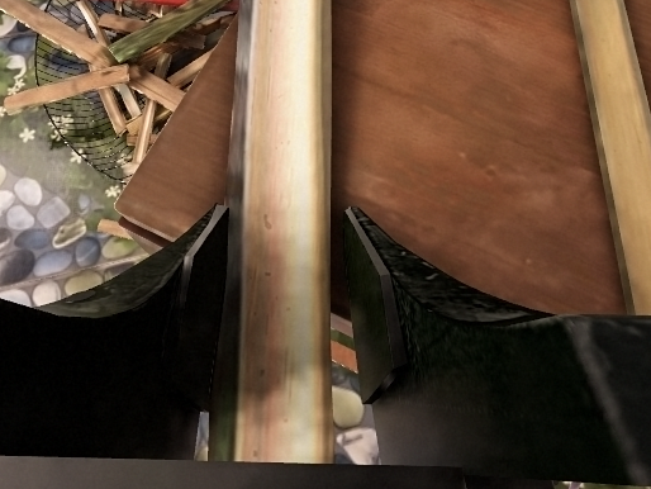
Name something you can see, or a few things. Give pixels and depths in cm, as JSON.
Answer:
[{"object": "pale yellow strip", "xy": [598, 5], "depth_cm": 19.1}, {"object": "long pale stick", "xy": [280, 288], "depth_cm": 14.6}, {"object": "long brown strip", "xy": [53, 28], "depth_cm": 48.9}]

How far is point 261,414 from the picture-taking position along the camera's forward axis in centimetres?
13.7

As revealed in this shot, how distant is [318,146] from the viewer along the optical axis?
0.16 metres

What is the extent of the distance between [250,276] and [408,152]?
8.3 centimetres

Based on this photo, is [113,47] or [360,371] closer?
[360,371]

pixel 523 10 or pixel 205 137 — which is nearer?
pixel 205 137

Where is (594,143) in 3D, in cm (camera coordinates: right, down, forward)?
(11.0, -4.3, 18.1)

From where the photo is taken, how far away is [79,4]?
1.718 feet

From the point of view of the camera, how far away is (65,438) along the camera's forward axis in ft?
0.15

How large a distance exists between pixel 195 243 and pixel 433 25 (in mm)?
155

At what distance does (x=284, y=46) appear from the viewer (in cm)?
16.5

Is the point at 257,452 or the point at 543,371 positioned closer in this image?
the point at 543,371

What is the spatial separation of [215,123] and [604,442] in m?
0.16

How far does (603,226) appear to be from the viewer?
172 millimetres

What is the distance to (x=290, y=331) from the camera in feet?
0.47

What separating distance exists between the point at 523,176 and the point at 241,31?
131 millimetres

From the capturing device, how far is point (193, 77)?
1.718ft

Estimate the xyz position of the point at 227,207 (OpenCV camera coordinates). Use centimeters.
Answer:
(-3.6, -1.4, 14.1)
